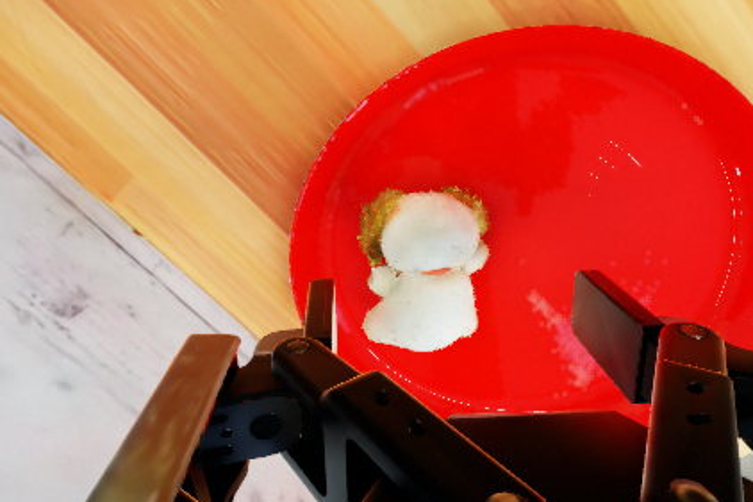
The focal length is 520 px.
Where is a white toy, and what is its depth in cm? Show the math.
Pixel: (436, 231)
Edges: (421, 193), (430, 350)
Apparent span = √((430 - 421)² + (350 - 193)²) = 157 px
Physical span ≈ 5.6 cm
Distance from the camera = focal length · physical span / apparent span = 520 · 5.6 / 157 = 18.5 cm
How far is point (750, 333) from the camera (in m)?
0.198
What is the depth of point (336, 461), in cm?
9.5
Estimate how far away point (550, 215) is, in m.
0.201
